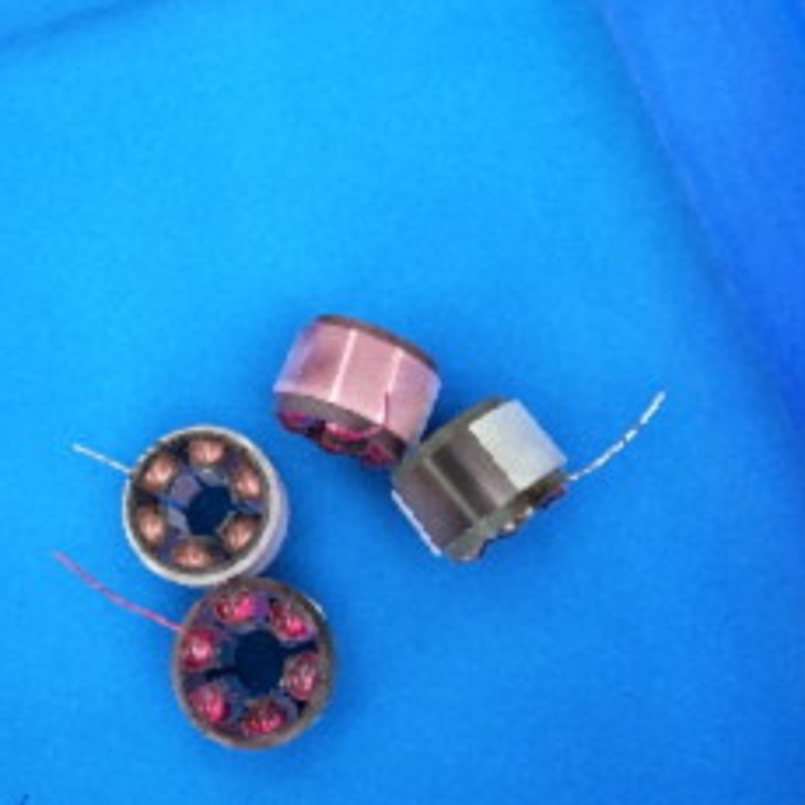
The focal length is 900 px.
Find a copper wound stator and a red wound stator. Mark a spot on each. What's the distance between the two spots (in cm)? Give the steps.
Copper wound stator: at (229, 467), depth ≈ 21.0 cm
Red wound stator: at (344, 411), depth ≈ 19.4 cm
Gap across the image ≈ 3.0 cm
Depth gap = 21.0 − 19.4 = 1.6 cm
Straight-line distance = √(gap across the image² + depth gap²) = √(3.0² + 1.6²) = 3.4 cm
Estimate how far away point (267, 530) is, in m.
0.199
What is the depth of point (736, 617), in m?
0.206
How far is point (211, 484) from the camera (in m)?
0.222
